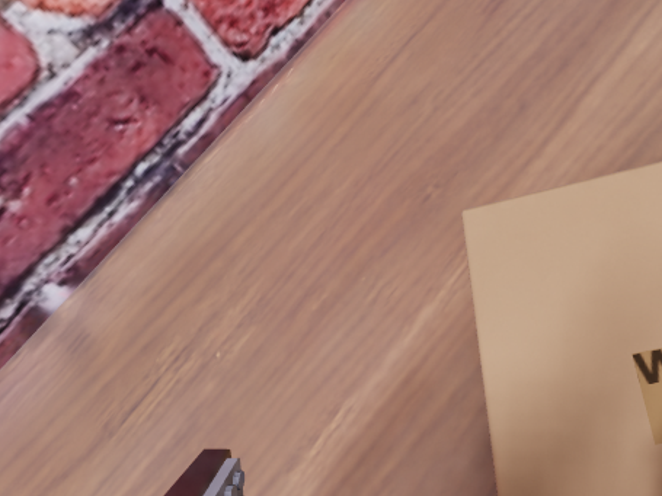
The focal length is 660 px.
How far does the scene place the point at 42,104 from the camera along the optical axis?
1.088 feet

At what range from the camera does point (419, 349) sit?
0.898ft

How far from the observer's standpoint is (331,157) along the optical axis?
13.69 inches

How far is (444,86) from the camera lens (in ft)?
1.11

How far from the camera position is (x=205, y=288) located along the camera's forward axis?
13.43 inches

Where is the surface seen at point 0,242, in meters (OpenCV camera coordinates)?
(-0.149, -0.003, 0.349)

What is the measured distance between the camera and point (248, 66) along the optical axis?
387mm

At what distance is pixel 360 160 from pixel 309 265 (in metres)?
0.06

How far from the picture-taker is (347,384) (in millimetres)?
282

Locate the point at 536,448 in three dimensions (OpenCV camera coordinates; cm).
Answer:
(5.5, 5.4, 16.8)

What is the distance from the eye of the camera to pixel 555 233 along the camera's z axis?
195 mm

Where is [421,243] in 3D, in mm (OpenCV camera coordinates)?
(43, -2, 298)

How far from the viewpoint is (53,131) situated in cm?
33.9
